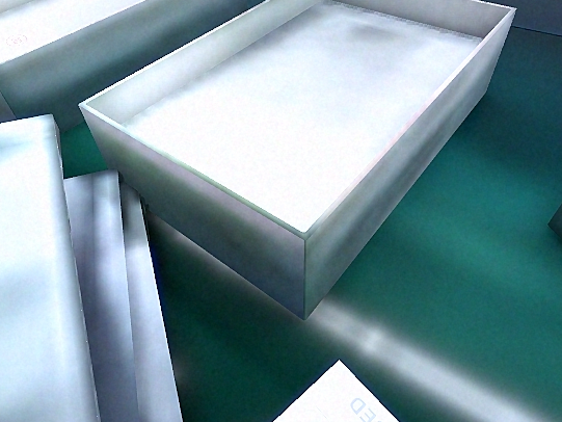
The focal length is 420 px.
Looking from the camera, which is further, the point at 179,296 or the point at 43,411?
the point at 179,296

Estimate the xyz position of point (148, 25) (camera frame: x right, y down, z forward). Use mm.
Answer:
(-79, -111, 240)

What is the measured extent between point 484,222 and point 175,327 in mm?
133

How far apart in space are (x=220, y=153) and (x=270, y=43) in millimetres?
94

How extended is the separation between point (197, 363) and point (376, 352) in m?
0.061

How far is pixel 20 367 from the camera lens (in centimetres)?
10.5

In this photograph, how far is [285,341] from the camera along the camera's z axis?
148 millimetres

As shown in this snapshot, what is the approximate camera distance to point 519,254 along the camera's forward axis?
16.8cm

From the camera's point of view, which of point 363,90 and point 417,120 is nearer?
point 417,120

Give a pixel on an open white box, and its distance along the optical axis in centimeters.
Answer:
(305, 94), 19.3 centimeters

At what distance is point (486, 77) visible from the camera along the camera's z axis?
8.69 inches

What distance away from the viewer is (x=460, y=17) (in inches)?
8.66

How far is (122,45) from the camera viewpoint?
0.233 m

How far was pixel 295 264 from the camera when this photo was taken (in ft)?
0.422

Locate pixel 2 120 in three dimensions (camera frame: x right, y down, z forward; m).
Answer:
(-0.160, -0.052, 0.231)

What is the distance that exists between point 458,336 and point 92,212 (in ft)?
0.472

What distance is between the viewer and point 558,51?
0.267 meters

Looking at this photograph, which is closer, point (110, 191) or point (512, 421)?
point (512, 421)
